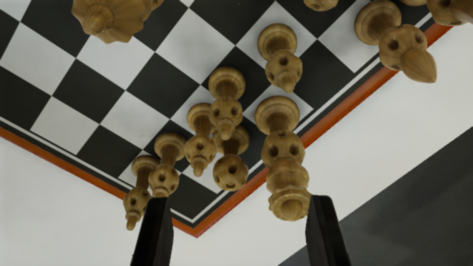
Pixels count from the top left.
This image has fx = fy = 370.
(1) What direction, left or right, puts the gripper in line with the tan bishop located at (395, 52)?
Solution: right
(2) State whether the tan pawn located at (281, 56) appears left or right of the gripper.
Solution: right
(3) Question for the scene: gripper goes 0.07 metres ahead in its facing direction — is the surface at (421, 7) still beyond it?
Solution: yes
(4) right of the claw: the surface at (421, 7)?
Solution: yes
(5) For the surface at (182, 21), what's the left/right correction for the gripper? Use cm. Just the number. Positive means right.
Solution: -3.6
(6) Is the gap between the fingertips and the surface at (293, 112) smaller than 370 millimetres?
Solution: yes
